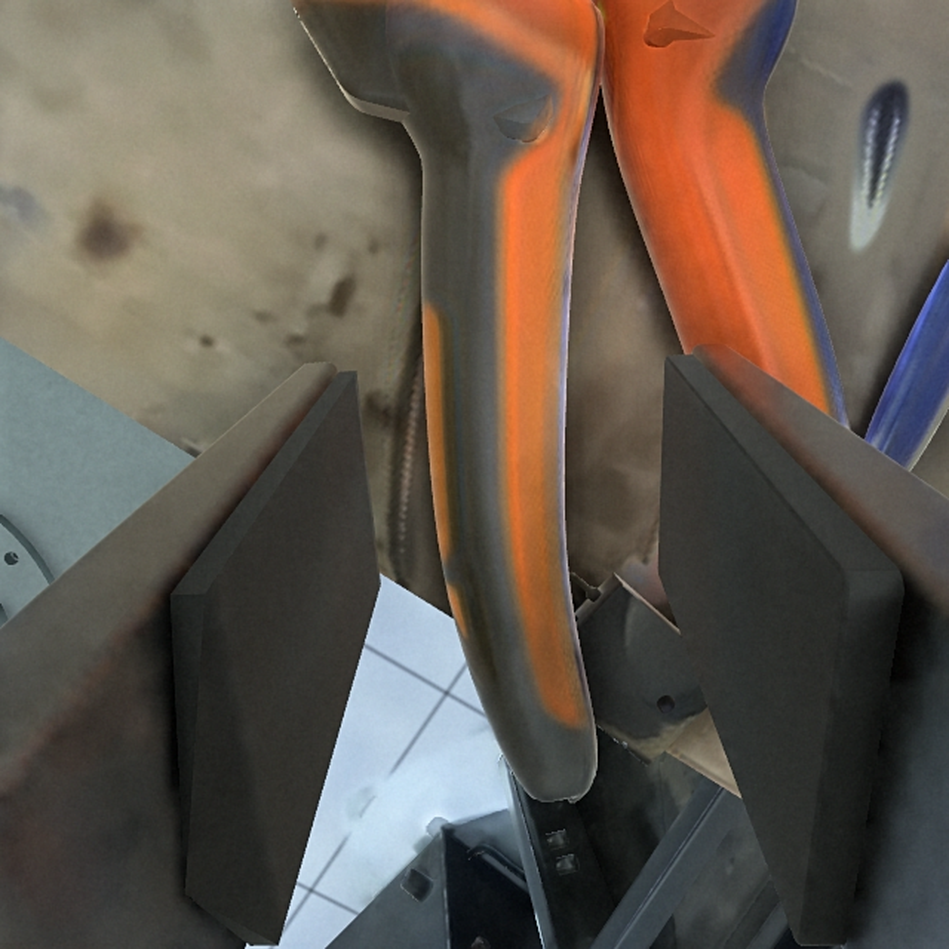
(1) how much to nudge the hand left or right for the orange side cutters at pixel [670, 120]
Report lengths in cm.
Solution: right: 1.8 cm
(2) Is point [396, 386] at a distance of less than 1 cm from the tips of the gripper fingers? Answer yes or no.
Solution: no
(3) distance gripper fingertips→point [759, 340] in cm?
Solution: 3.9 cm
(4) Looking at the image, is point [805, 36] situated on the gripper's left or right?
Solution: right
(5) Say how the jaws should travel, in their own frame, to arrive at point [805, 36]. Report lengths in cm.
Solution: right: 4.2 cm, up: 5.2 cm, forward: 4.3 cm
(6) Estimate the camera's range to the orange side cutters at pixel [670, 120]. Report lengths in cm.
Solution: 9.8 cm
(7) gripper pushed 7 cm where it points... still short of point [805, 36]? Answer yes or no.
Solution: no
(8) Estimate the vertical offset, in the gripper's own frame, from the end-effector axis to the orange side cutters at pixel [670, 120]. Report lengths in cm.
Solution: up: 4.0 cm
